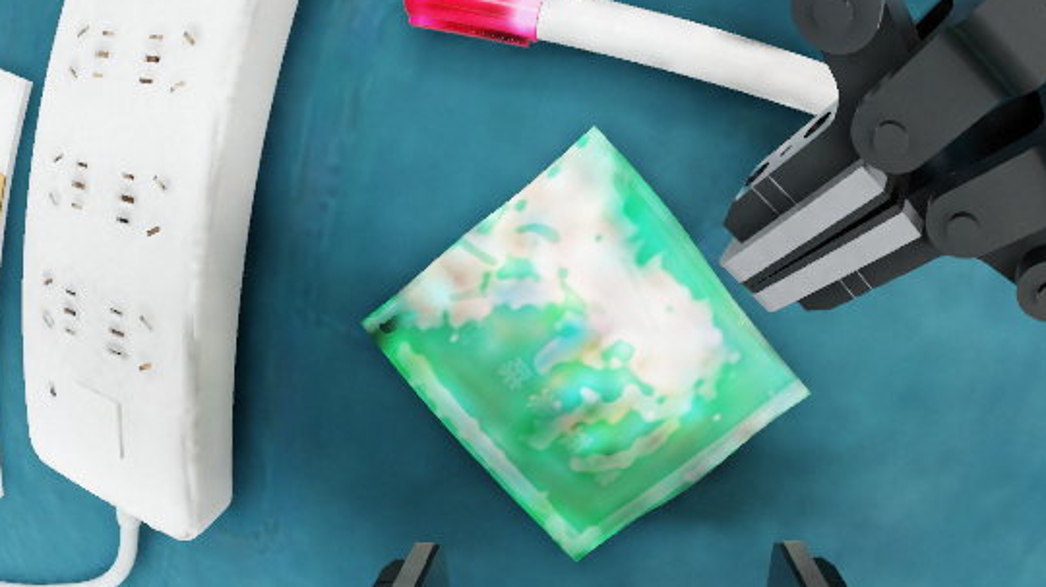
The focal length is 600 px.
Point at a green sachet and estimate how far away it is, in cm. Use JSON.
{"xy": [578, 312], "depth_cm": 16.0}
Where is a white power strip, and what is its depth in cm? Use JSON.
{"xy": [123, 128], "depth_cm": 13.5}
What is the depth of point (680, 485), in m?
0.169
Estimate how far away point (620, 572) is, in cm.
17.6
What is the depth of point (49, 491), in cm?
18.0
